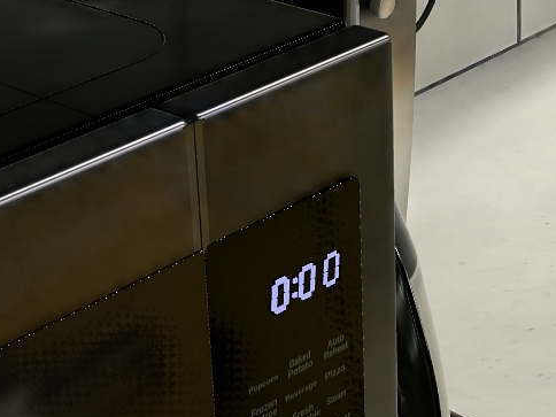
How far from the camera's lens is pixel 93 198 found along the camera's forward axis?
1.834 feet

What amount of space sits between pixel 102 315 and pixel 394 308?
0.15m

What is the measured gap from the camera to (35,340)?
55.5 cm

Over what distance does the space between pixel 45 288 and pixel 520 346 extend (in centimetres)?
59.1

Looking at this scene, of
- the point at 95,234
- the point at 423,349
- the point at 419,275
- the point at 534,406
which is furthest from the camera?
the point at 534,406

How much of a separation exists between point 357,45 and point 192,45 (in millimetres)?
58

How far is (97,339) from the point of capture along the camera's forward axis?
575 mm

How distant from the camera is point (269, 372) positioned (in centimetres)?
64.5

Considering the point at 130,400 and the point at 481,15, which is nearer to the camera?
the point at 130,400

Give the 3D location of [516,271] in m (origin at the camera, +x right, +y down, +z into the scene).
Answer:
(0.156, 0.041, 1.189)

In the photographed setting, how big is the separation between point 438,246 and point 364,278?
22.03 inches

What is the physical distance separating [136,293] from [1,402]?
0.06 meters

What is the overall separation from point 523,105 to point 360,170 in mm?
816

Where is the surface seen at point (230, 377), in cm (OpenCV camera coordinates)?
(-1.7, 5.9, 63.0)

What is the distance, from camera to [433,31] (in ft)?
4.82

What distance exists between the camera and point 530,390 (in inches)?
41.51

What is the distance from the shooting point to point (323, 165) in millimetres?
637

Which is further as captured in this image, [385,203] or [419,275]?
[419,275]

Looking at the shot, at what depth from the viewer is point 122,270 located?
577mm

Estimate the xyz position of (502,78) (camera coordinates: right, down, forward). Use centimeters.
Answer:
(18.6, -10.7, 150.3)

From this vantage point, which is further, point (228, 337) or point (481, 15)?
point (481, 15)

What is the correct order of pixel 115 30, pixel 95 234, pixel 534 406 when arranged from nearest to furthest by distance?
pixel 95 234 → pixel 115 30 → pixel 534 406

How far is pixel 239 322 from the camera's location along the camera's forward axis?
2.053 feet
